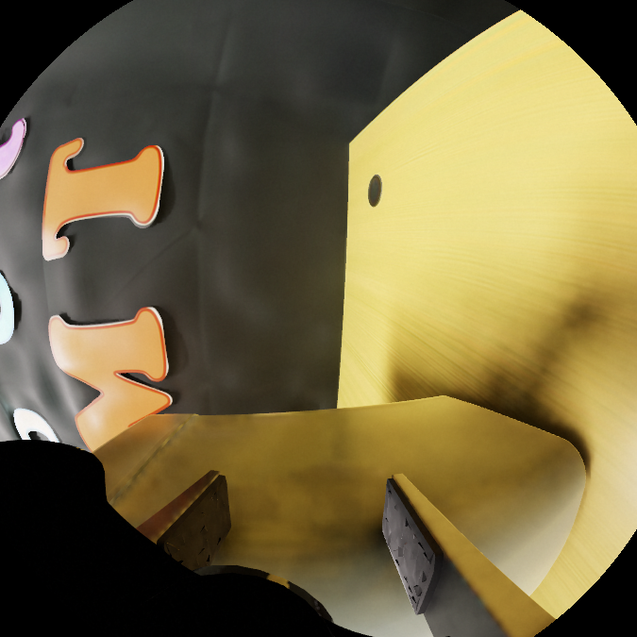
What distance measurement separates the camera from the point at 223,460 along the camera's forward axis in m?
0.124

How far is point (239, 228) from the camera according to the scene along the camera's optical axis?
0.469 meters

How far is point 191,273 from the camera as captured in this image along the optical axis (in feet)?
1.498

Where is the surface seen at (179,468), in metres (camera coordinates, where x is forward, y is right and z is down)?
(0.109, -0.075, 0.080)

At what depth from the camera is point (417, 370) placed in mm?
318

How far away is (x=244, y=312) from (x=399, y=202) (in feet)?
1.177

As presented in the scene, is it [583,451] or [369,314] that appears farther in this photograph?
[369,314]

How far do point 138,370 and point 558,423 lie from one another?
0.636m

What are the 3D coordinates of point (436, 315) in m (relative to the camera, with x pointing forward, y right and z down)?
(0.278, 0.136, -0.004)

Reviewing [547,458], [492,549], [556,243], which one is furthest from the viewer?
[556,243]

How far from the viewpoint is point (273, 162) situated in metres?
0.468

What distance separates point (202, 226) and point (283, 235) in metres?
0.165

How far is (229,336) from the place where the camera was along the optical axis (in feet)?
1.715

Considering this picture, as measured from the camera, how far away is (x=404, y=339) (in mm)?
352

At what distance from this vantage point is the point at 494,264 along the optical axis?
0.187 meters

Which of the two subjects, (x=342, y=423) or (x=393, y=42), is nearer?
(x=342, y=423)

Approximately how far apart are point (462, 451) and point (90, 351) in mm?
622

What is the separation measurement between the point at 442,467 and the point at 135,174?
0.609 metres

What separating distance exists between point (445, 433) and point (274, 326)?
455mm

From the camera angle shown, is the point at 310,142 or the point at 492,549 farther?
the point at 310,142

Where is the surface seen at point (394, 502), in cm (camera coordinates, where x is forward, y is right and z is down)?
(6.2, 2.3, 5.5)

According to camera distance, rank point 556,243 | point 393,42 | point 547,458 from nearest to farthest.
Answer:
point 547,458 < point 556,243 < point 393,42

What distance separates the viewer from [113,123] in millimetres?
311
